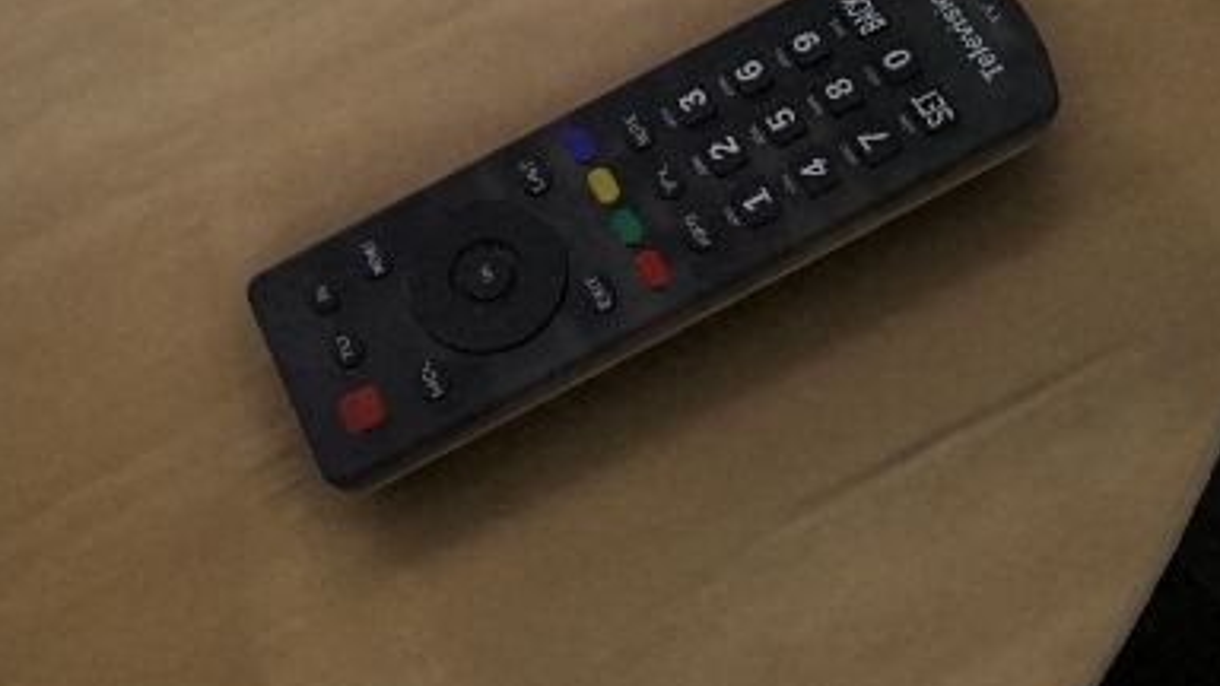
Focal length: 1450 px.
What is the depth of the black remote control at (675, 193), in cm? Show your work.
Actual size ≈ 15.9 cm
Endpoints: (289, 395), (1025, 11)
Size in pixels = √((1025 - 289)² + (395 - 11)²) = 830 px
Distance from the camera = focal length · actual size / size in pixels = 1450 · 15.9 / 830 = 27.8 cm
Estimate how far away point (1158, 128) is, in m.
0.290
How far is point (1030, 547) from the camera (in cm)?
26.2
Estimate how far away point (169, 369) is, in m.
0.306
